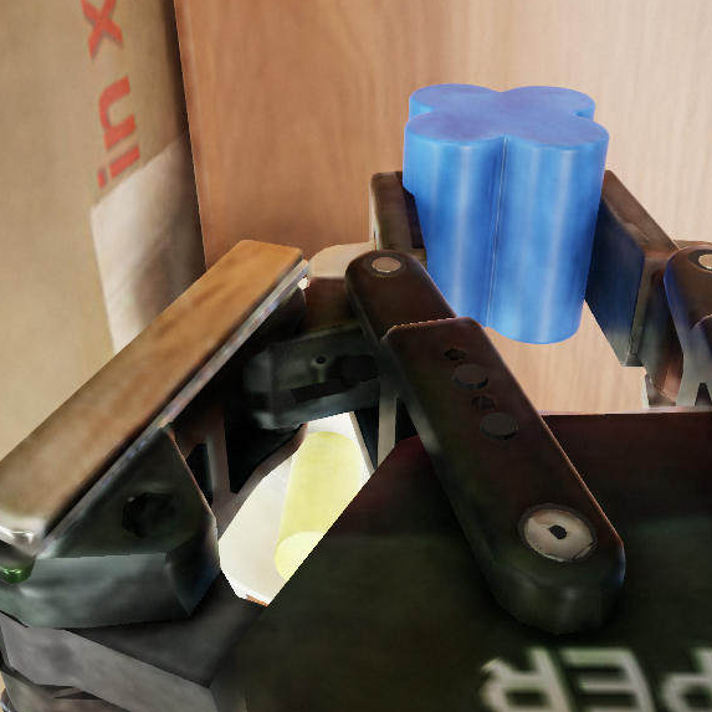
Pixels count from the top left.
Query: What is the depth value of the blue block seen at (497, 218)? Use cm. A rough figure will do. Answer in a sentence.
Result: The distance from the camera to the blue block seen at (497, 218) is 15 centimetres.
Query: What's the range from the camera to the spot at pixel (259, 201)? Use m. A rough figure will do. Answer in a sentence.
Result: From where the picture was taken, the spot at pixel (259, 201) is about 0.31 metres away.
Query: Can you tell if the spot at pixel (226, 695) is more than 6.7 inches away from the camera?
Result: nope
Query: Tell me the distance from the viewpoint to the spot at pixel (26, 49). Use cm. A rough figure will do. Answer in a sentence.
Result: The spot at pixel (26, 49) appears at a camera distance of 24 centimetres.
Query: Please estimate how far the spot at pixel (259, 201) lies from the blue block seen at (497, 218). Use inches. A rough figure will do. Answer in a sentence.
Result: The direct distance between the spot at pixel (259, 201) and the blue block seen at (497, 218) works out to 7 inches.
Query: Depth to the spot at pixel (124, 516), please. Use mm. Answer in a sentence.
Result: The depth of the spot at pixel (124, 516) is 84 millimetres.
